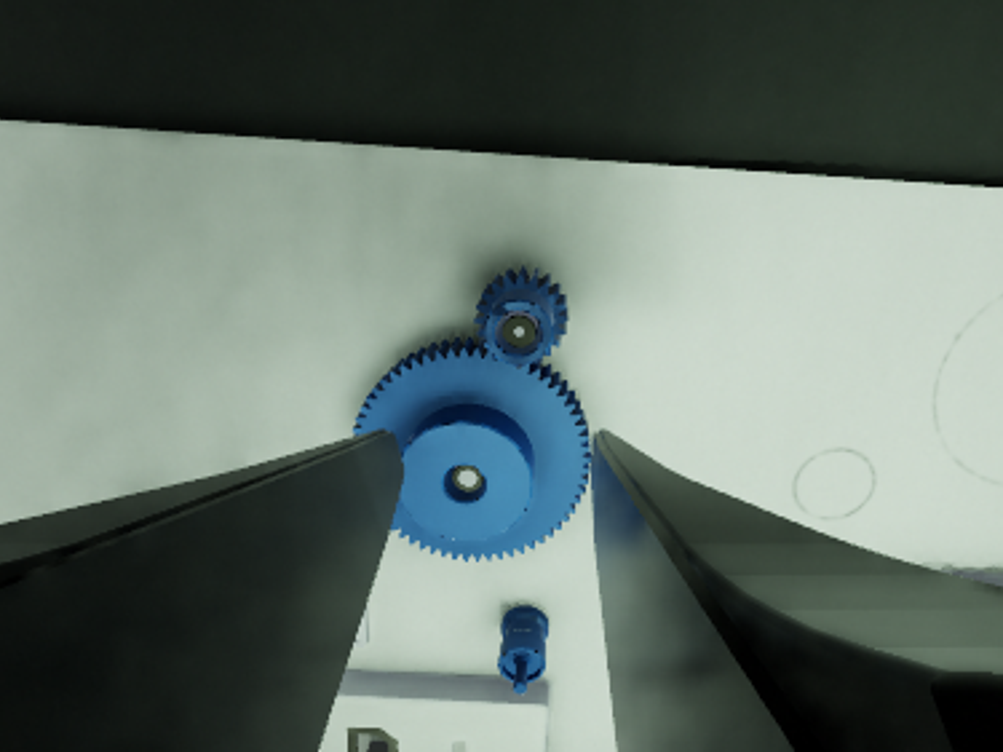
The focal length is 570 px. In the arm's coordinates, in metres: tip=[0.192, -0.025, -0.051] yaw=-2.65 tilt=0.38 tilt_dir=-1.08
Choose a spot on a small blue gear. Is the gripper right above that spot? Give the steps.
Small blue gear: at (530, 293)
Spot straight below the gripper: (515, 365)
Error right in the image ≈ 0.005 m
Error up in the image ≈ 0.019 m
Image right, in the arm's axes = (cos(yaw), sin(yaw)) = (cos(-2.65), sin(-2.65)) = (-0.882, -0.472)
Image up, in the arm's axes = (-sin(yaw), cos(yaw)) = (0.472, -0.882)
Move = error right × image right + error up × image up = 0.005 × (-0.882, -0.472) + 0.019 × (0.472, -0.882) = (0.005, -0.019) m
Target = tip + move = (0.192, -0.025) + (0.005, -0.019) = (0.197, -0.044) m
Length of the move = √(0.005² + (-0.019)²) = 0.01965 m
Lined up (within 0.02 m)? 0.01965 < 0.02, so yes
